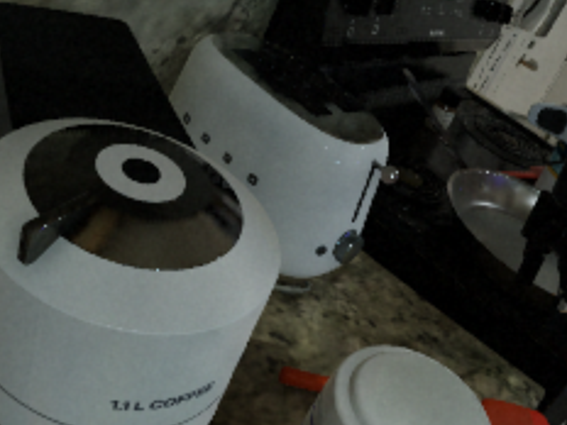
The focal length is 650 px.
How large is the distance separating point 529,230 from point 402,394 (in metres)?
0.375

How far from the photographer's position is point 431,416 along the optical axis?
0.348 metres

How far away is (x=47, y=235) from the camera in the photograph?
22.2 centimetres

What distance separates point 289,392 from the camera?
62.5 cm

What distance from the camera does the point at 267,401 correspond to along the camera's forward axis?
1.984ft

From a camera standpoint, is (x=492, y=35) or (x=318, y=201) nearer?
(x=318, y=201)

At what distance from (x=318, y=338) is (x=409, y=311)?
155 mm

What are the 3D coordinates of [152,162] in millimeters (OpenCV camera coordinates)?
(-56, -21, 274)

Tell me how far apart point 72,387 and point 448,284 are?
652mm

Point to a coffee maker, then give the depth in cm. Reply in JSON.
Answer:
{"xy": [47, 304], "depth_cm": 21.7}

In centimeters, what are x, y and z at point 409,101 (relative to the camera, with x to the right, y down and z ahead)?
(24.7, -22.0, 125.3)

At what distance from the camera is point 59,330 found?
0.222m

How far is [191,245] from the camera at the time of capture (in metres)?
0.249

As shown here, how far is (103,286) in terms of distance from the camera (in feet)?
0.740

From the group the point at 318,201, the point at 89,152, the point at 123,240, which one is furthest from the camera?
the point at 318,201

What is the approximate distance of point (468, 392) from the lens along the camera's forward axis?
0.382m

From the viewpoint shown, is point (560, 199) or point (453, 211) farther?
point (453, 211)

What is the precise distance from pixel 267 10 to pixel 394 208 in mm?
326
